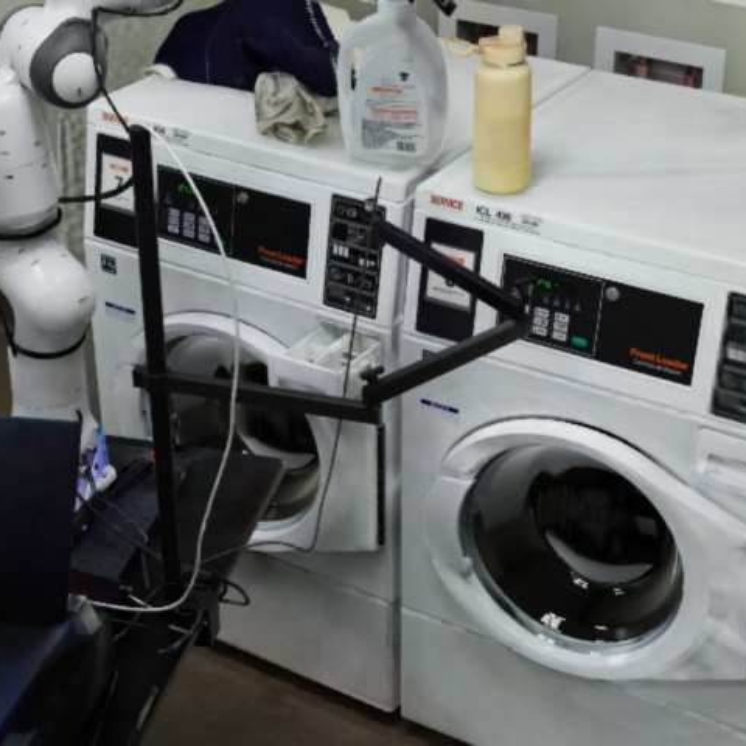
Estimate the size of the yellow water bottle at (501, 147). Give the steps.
True span ≈ 20.8 cm
Edges: (501, 194), (503, 65)
Apparent span = √((503 - 501)² + (194 - 65)²) = 129 px
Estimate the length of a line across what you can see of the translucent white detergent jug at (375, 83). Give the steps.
True span ≈ 18.7 cm
Edges: (337, 83), (447, 83)
Apparent span = 447 - 337 = 110 px
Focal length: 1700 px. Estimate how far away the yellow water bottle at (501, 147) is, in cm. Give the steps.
Distance = focal length × true span / apparent span = 1700 × 20.8 / 129 = 274.1 cm
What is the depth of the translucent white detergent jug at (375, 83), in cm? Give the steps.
Distance = focal length × true span / apparent span = 1700 × 18.7 / 110 = 289.0 cm
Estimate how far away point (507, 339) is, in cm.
229.0
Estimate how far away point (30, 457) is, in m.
2.149
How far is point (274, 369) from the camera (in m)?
2.823
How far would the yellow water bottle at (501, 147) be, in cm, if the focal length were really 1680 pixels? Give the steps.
Distance = focal length × true span / apparent span = 1680 × 20.8 / 129 = 270.9 cm
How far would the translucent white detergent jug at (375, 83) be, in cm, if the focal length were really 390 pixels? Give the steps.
Distance = focal length × true span / apparent span = 390 × 18.7 / 110 = 66.3 cm
